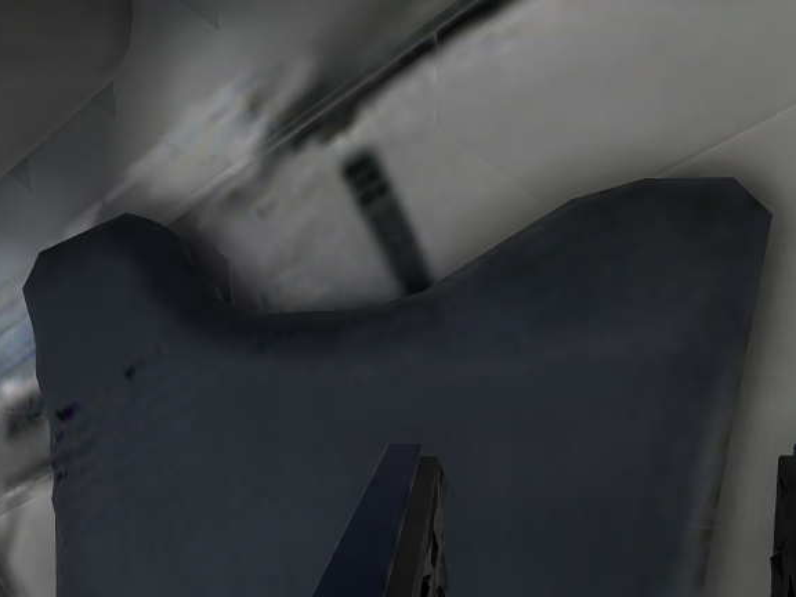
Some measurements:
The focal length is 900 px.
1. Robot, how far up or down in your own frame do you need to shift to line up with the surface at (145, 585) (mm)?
Go 34 mm down.
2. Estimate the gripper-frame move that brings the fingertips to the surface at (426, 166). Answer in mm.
The move is 23 mm left, 41 mm up and 45 mm forward.
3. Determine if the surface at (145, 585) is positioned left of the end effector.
Yes
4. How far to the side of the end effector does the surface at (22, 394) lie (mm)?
Estimate: 111 mm left.
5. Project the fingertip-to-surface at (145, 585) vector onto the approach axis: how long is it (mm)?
59 mm ahead.
